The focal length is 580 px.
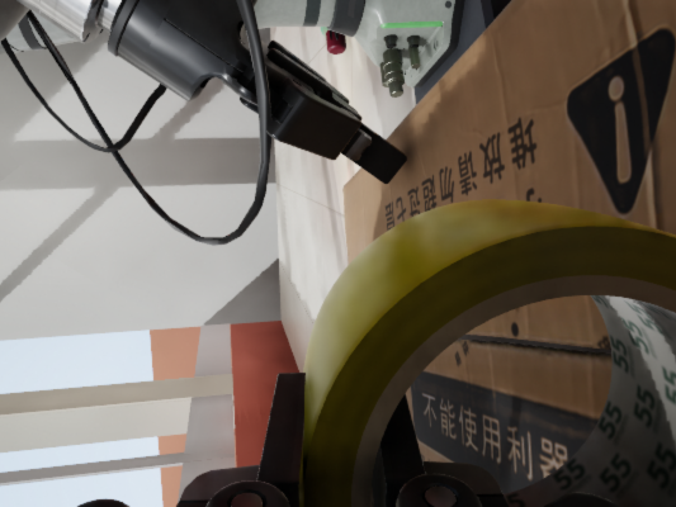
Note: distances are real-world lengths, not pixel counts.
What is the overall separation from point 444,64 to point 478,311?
2.337ft

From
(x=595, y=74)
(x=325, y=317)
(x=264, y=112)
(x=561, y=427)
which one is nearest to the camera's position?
(x=325, y=317)

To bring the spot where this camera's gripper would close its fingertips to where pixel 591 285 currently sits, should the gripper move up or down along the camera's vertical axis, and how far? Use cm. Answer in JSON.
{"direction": "up", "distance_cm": 3.0}

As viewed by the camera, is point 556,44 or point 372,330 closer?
point 372,330

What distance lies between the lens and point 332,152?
0.33 meters

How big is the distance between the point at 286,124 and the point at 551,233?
213mm

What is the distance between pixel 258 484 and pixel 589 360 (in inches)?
6.09

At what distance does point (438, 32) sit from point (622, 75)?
1.911ft

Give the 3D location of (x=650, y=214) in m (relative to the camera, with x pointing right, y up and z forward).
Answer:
(0.088, 0.011, 0.163)

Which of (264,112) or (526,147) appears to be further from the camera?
(264,112)

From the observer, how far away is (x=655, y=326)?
125mm

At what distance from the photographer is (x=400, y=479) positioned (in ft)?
0.30

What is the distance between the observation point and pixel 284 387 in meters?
0.12

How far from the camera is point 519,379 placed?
9.84 inches

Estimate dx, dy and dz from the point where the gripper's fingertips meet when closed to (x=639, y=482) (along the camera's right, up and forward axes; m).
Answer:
(0.071, -0.019, 0.009)

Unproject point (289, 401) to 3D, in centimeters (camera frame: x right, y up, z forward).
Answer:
(-1.0, -2.9, 11.4)

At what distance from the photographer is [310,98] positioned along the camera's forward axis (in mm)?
286

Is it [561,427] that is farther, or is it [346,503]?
[561,427]

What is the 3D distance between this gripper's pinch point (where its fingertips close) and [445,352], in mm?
213

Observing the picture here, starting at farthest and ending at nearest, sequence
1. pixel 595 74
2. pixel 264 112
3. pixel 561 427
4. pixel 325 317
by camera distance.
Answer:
pixel 264 112 > pixel 561 427 > pixel 595 74 > pixel 325 317

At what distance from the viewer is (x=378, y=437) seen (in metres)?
0.10

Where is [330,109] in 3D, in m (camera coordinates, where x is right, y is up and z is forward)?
(-0.004, 0.075, 0.301)

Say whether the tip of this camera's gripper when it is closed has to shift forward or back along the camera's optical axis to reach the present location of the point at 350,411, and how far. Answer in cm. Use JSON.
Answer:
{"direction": "back", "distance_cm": 3.1}

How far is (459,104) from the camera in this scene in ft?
0.94

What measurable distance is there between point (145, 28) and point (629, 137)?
0.23m

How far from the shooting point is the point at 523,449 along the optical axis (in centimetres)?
24.8
